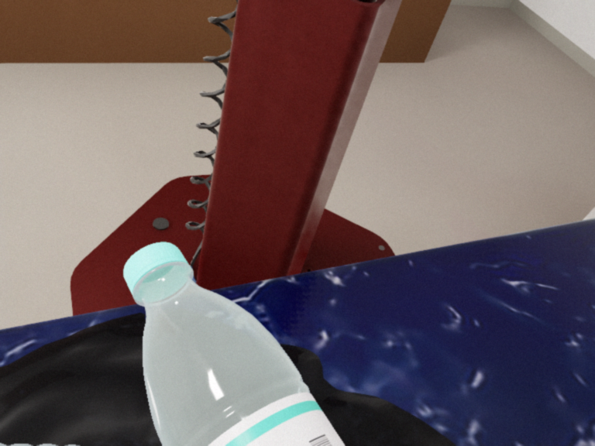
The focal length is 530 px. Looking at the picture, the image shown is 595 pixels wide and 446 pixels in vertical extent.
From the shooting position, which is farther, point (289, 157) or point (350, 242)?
point (350, 242)

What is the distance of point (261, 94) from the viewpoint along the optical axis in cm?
56.6

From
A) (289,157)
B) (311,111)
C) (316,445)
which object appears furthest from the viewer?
(289,157)

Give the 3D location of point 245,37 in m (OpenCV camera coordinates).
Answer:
(-0.053, -0.188, 0.533)

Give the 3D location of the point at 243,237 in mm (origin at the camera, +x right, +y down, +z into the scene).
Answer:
(-74, 20, 720)

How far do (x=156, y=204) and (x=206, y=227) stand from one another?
10.48 inches

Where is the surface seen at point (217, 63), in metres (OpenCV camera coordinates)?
(-0.101, -0.201, 0.664)

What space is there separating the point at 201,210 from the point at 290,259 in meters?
0.324

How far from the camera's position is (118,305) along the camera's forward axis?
81.1 cm

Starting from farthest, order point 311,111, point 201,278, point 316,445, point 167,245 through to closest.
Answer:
point 201,278
point 311,111
point 167,245
point 316,445

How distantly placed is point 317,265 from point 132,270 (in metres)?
0.714

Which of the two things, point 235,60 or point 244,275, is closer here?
point 235,60

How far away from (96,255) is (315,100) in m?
0.509

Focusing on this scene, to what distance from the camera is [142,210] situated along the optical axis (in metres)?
0.954

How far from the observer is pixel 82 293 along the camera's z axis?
2.663 feet

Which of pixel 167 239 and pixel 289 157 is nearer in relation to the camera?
pixel 289 157

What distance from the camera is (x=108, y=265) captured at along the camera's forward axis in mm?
857

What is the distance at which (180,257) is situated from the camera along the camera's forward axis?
266 mm

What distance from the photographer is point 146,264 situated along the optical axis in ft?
0.837

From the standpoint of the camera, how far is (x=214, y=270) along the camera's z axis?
0.794 m

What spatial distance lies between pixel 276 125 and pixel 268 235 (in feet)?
0.560

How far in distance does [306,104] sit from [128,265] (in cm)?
33.8

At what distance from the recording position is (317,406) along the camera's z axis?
8.57 inches
